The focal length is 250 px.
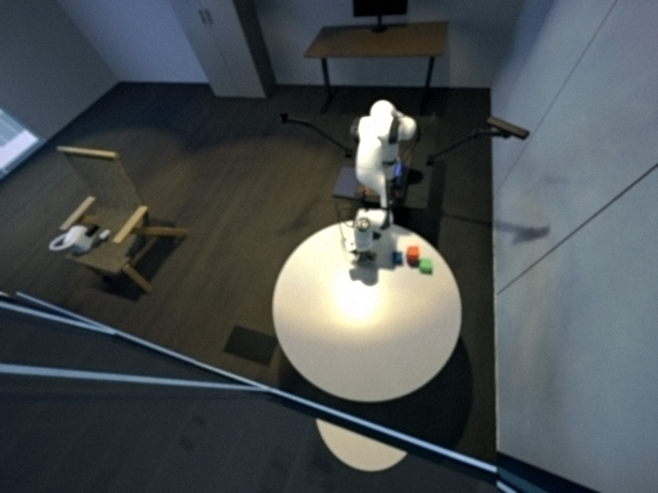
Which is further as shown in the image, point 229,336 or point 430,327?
point 229,336

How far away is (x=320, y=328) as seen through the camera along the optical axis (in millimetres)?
1304

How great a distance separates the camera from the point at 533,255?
1523mm

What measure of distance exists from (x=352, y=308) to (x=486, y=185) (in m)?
2.080

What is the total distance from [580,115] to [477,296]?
50.10 inches

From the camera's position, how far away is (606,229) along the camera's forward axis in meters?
1.018

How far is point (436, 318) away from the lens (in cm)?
125.3

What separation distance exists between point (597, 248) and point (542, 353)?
576mm

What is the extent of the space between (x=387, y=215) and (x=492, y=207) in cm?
175.1

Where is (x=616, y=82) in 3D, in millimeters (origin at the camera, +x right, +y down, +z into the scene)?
(1265, -722, 1117)

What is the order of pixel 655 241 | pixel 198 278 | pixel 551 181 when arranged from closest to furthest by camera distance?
pixel 655 241
pixel 551 181
pixel 198 278

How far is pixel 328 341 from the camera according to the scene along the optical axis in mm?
1265

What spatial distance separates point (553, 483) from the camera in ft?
3.410

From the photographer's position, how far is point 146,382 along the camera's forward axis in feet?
2.531

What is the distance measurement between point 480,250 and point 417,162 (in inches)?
39.99

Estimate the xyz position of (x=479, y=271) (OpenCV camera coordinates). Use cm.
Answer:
(122.9, 20.8, 208.0)

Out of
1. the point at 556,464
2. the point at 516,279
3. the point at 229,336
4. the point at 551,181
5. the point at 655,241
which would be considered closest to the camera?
the point at 655,241

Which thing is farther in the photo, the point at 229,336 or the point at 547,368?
the point at 229,336

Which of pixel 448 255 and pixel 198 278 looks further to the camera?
pixel 198 278

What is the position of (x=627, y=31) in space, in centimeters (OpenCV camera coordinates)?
(130.4, -93.9, 110.9)

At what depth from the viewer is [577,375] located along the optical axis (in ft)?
3.373

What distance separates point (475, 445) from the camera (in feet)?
5.038

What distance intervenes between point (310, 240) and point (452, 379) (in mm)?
1347
